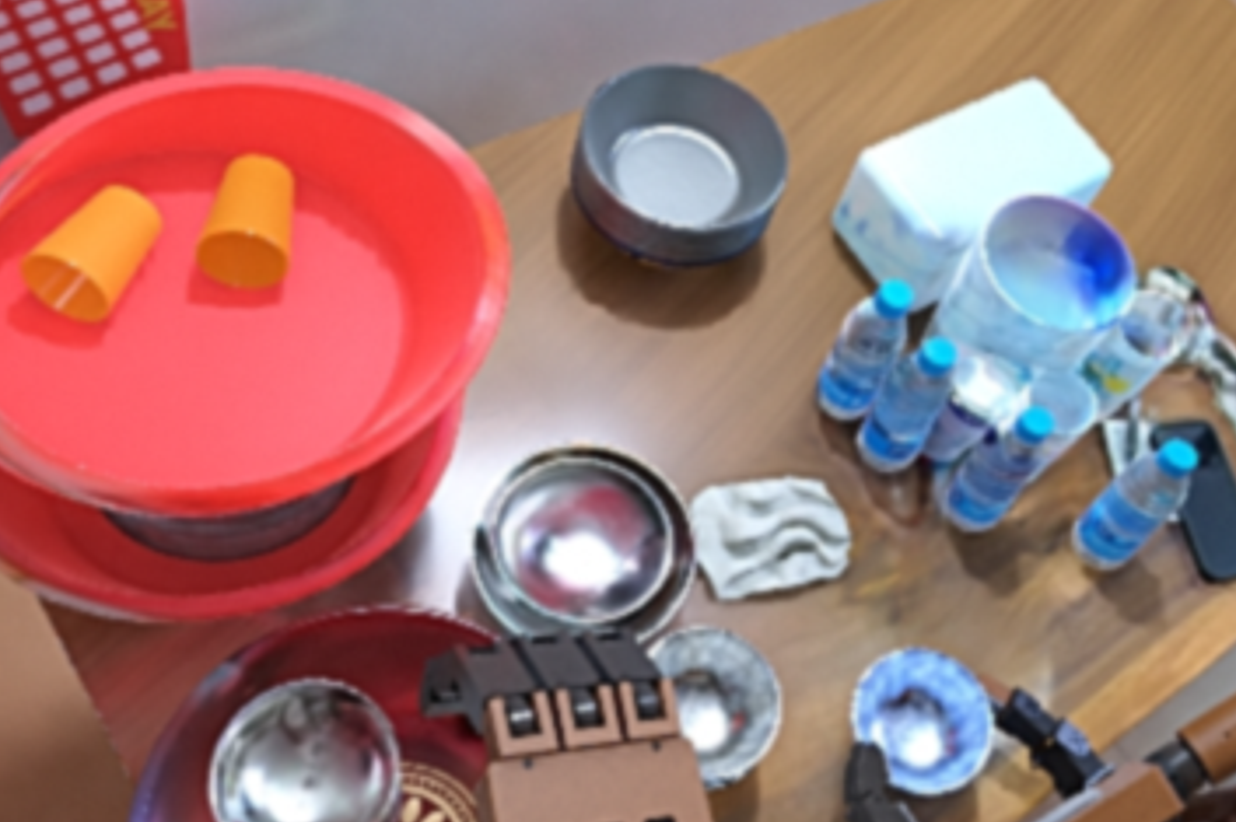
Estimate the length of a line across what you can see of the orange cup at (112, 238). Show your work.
True span ≈ 10.5 cm
Opposite edges: (47, 303), (148, 203)
Apparent span = sqrt((148 - 47)^2 + (303 - 203)^2) = 142 px
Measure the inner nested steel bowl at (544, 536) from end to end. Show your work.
True span ≈ 15.0 cm
Opposite edges: (490, 540), (675, 540)
Apparent span = 675 - 490 = 185 px
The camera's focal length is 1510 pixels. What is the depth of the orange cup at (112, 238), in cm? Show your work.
Depth = focal length * true span / apparent span = 1510 * 10.5 / 142 = 111.7 cm
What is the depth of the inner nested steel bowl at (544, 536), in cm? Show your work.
Depth = focal length * true span / apparent span = 1510 * 15.0 / 185 = 122.4 cm
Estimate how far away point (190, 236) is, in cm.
119.7
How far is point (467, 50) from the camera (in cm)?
205.2
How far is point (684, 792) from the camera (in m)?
0.823
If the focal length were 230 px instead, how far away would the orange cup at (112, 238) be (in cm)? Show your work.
Depth = focal length * true span / apparent span = 230 * 10.5 / 142 = 17.0 cm
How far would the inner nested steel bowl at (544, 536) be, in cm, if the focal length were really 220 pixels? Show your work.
Depth = focal length * true span / apparent span = 220 * 15.0 / 185 = 17.8 cm
